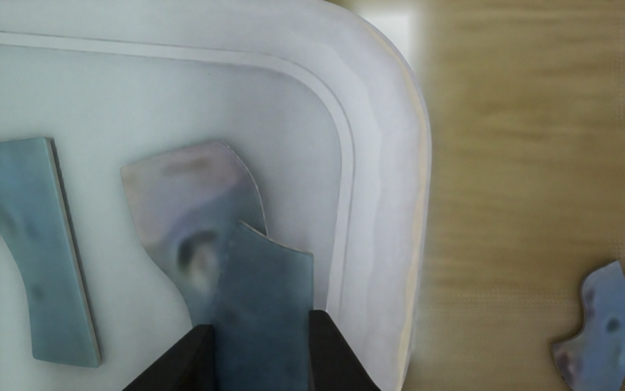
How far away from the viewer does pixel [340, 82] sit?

14.4 centimeters

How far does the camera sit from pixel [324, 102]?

14.3 centimeters

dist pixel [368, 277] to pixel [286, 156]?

3.4 centimeters

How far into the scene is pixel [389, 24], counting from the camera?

20.7 centimeters

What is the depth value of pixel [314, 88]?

14.3 centimeters

